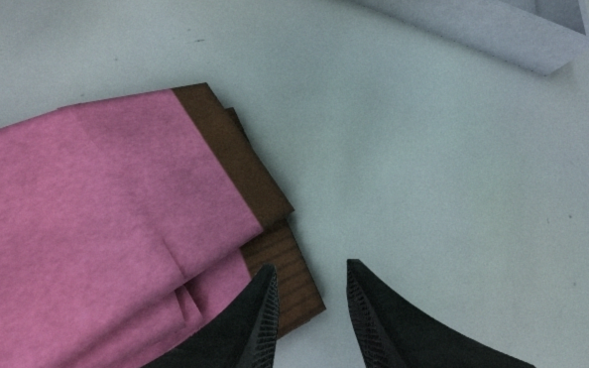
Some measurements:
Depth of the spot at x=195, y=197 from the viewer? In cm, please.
13.3
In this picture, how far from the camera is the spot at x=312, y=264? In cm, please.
15.3
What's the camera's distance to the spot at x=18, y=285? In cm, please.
10.2
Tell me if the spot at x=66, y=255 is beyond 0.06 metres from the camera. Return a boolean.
true
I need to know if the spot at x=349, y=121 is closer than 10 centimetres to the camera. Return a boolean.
false
